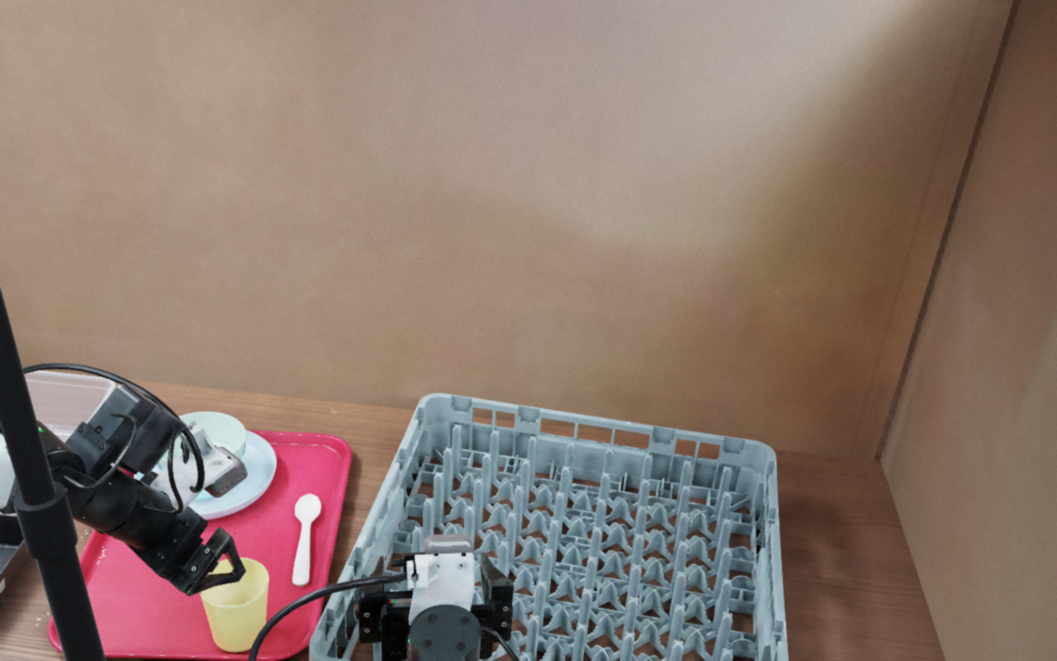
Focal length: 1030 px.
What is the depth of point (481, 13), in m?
1.26
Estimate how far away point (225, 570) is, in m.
1.17
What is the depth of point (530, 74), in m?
1.29
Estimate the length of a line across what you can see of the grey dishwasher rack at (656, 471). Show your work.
True size ≈ 50.6 cm
Edge pixels: (370, 510), (781, 572)
Size in pixels = √((781 - 370)² + (572 - 510)²) = 416 px
